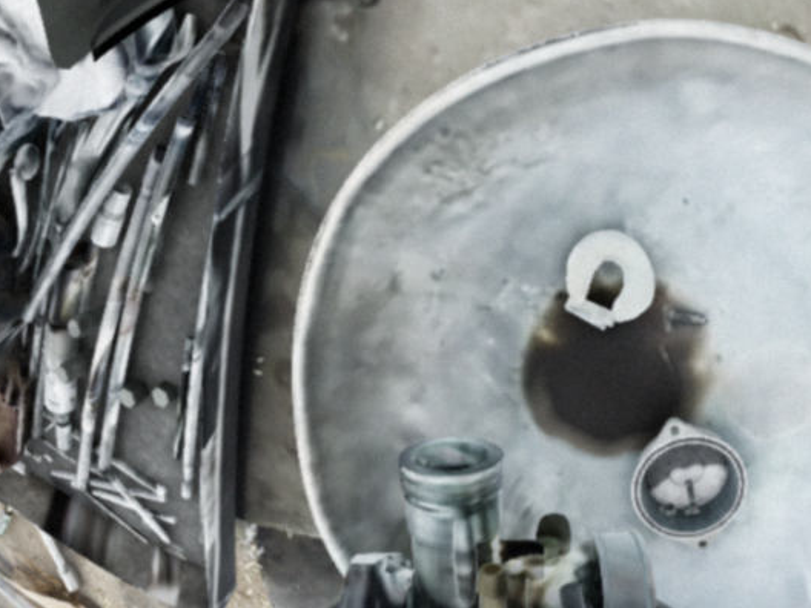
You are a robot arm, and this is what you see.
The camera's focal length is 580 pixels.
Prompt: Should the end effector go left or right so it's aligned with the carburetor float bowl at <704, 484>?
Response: Pretty sure it's right.

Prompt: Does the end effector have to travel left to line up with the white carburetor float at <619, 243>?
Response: Nope.

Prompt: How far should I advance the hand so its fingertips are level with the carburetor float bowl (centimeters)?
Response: Approximately 11.6 centimeters.

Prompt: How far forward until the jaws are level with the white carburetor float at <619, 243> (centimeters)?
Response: 14.5 centimeters.

